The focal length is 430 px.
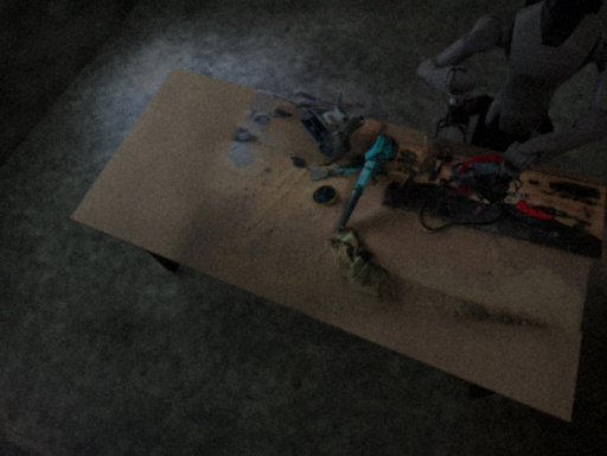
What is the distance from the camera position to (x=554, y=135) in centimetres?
163.0

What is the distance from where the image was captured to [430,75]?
6.268 ft

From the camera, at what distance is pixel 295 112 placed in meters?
2.269

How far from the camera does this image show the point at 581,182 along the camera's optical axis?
190.1 centimetres

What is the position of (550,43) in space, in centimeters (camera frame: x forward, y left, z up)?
(163.0, -93.6, 69.8)

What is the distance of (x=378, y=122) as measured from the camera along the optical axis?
7.146 ft

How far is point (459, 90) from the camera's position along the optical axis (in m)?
1.732

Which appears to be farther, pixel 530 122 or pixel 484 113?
pixel 484 113

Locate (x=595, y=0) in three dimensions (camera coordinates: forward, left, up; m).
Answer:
(1.378, -0.935, 0.727)

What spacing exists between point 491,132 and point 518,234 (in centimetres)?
97.0

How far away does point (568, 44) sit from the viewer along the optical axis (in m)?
1.614

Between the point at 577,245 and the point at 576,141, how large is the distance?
1.414 ft

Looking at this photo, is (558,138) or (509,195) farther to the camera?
(509,195)

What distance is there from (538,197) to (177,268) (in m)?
2.167

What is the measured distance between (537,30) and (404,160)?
720 mm

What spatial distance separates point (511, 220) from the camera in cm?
185.7
